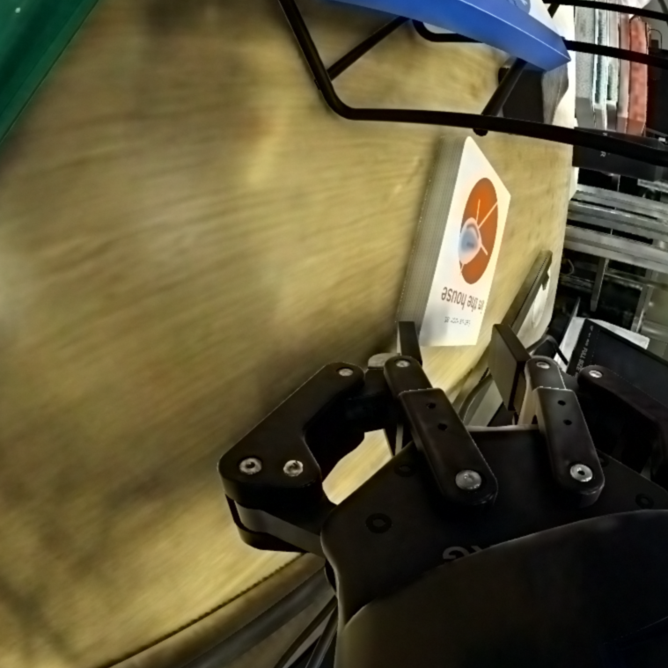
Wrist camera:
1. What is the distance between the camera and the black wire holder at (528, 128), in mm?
75
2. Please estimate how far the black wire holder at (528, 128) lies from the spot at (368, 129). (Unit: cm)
6.5
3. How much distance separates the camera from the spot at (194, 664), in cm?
10.2
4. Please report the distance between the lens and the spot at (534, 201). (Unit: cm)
32.4
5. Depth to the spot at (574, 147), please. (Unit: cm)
51.2
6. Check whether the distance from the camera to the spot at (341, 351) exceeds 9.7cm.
Yes
